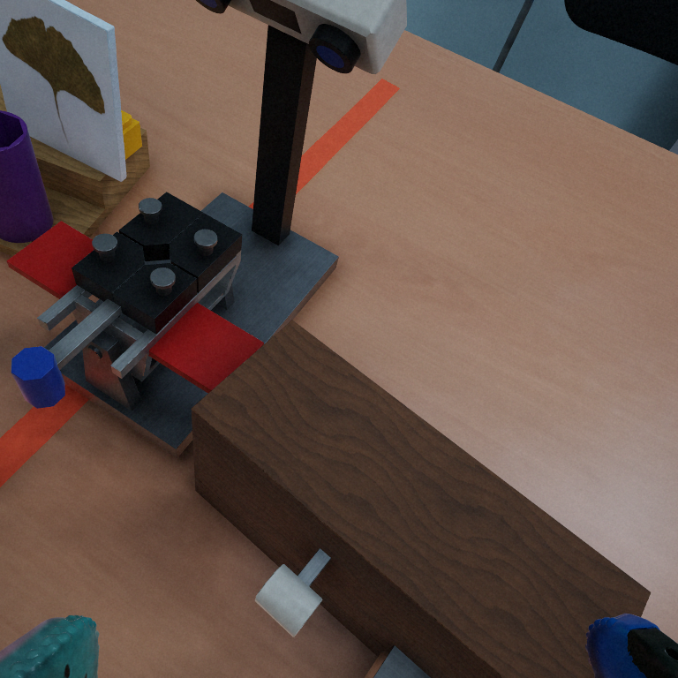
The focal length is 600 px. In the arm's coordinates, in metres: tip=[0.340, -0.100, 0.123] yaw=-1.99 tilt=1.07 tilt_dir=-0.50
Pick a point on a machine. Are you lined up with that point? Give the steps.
Machine: pixel (167, 354)
Where the gripper would land if it went straight down: below the image
Offset right in the image ≈ -0.059 m
Offset up in the image ≈ 0.132 m
Image right, in the arm's axes = (cos(yaw), sin(yaw)) = (cos(-1.99), sin(-1.99)) = (-0.407, -0.913)
Image up, in the arm's axes = (-sin(yaw), cos(yaw)) = (0.913, -0.407)
Move = offset right · image right + offset up · image up = -0.059 · (-0.407, -0.913) + 0.132 · (0.913, -0.407) = (0.145, 0.000) m
Target = tip + move = (0.340, -0.100) + (0.145, 0.000) = (0.485, -0.100) m
Length of the move = √(0.145² + 0.000²) = 0.145 m
Lined up (within 0.02 m)? 0.145 ≥ 0.02, so no
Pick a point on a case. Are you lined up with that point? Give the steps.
Case: pixel (355, 535)
Where the gripper would land if it went straight down: below the image
Offset right in the image ≈ 0.022 m
Offset up in the image ≈ 0.045 m
Image right, in the arm's axes = (cos(yaw), sin(yaw)) = (cos(-1.99), sin(-1.99)) = (-0.407, -0.913)
Image up, in the arm's axes = (-sin(yaw), cos(yaw)) = (0.913, -0.407)
Move = offset right · image right + offset up · image up = 0.022 · (-0.407, -0.913) + 0.045 · (0.913, -0.407) = (0.032, -0.038) m
Target = tip + move = (0.340, -0.100) + (0.032, -0.038) = (0.372, -0.138) m
Length of the move = √(0.032² + (-0.038)²) = 0.050 m
Lined up (within 0.02 m)? 0.050 ≥ 0.02, so no
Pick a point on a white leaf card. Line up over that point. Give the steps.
White leaf card: pixel (68, 86)
Where the gripper would land if it went straight down: below the image
Offset right in the image ≈ -0.136 m
Offset up in the image ≈ 0.296 m
Image right, in the arm's axes = (cos(yaw), sin(yaw)) = (cos(-1.99), sin(-1.99)) = (-0.407, -0.913)
Image up, in the arm's axes = (-sin(yaw), cos(yaw)) = (0.913, -0.407)
Move = offset right · image right + offset up · image up = -0.136 · (-0.407, -0.913) + 0.296 · (0.913, -0.407) = (0.326, 0.004) m
Target = tip + move = (0.340, -0.100) + (0.326, 0.004) = (0.666, -0.096) m
Length of the move = √(0.326² + 0.004²) = 0.326 m
Lined up before moving (within 0.02 m)? 0.326 ≥ 0.02, so no
